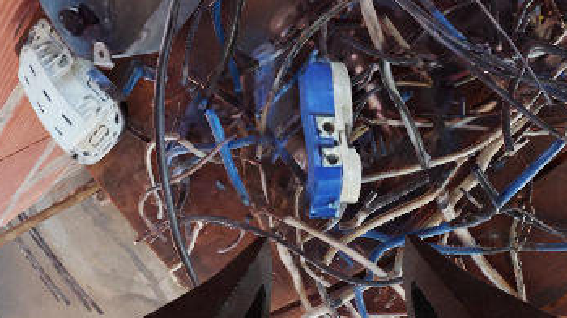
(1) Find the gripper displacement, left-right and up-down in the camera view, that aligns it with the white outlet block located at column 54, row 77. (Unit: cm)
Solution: left: 16.1, then up: 3.6
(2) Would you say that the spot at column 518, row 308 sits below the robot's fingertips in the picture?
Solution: yes
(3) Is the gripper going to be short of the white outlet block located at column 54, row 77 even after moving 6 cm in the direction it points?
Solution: yes
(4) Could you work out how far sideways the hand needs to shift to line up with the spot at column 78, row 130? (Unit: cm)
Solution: left: 15.0
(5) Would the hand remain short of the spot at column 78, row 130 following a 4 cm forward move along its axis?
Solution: yes
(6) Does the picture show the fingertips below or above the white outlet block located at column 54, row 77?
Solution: below
